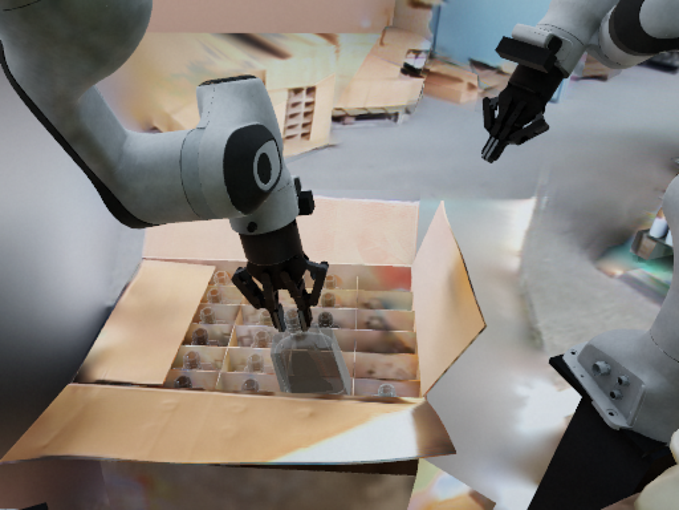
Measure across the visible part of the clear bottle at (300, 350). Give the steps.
Actual span ≈ 10.4 cm
Opposite edges: (270, 349), (340, 352)
Apparent span = √((340 − 270)² + (352 − 349)²) = 70 px
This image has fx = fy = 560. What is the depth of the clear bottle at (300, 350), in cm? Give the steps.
Depth = focal length × actual span / apparent span = 560 × 10.4 / 70 = 83.2 cm
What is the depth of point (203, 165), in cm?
53.4
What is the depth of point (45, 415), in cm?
79.4
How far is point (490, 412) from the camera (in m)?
1.725
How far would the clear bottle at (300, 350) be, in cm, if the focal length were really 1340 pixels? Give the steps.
Depth = focal length × actual span / apparent span = 1340 × 10.4 / 70 = 199.1 cm
